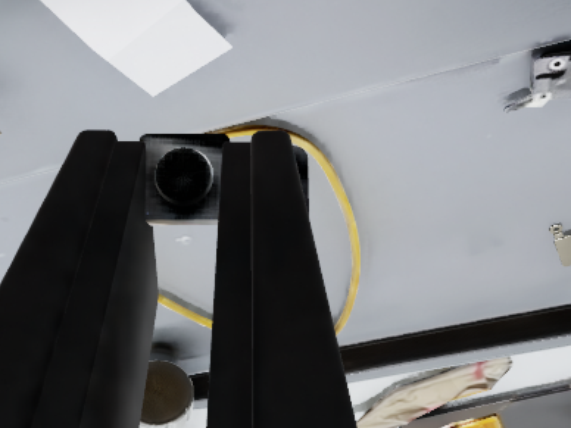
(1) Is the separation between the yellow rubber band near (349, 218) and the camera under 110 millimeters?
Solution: No
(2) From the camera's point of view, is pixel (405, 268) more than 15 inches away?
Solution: No
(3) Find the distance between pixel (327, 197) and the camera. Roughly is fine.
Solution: About 15 centimeters
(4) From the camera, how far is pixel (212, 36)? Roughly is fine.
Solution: About 12 centimeters
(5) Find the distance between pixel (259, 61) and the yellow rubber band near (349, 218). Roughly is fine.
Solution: About 4 centimeters
